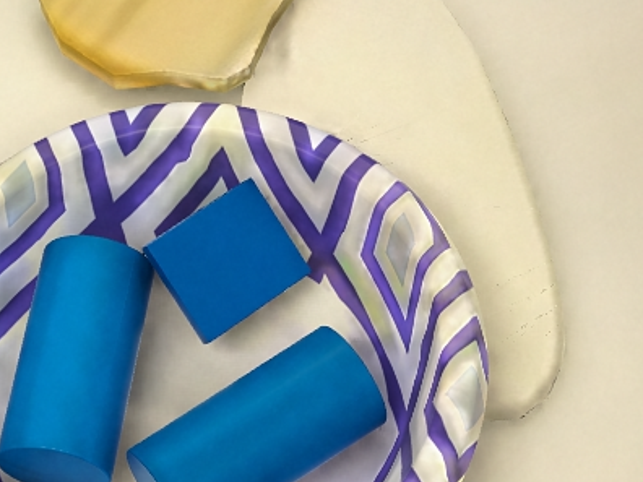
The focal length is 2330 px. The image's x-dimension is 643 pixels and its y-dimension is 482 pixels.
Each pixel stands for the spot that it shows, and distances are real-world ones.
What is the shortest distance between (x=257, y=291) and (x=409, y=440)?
0.058 metres

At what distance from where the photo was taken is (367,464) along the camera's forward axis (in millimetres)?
595

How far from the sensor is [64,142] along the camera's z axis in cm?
60.5

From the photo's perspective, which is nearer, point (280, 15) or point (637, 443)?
point (637, 443)

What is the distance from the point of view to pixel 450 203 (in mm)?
636

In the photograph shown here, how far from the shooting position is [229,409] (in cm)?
57.3

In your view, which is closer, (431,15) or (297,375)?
(297,375)

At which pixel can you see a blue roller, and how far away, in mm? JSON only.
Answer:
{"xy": [78, 315], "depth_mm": 584}

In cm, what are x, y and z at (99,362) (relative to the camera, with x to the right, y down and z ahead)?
(-5.5, 3.0, 58.1)

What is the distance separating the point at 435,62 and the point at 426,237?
85 mm

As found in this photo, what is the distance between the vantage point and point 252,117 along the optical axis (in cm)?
60.6

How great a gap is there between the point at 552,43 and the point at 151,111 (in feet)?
0.409

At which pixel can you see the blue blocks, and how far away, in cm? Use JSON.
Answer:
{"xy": [215, 278], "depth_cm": 59.9}

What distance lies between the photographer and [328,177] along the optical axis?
0.601 m

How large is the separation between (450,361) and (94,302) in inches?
3.58

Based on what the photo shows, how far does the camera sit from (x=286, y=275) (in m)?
0.608

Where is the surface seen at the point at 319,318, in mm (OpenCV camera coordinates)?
(-1, 21, 617)

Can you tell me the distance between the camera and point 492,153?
64.3cm
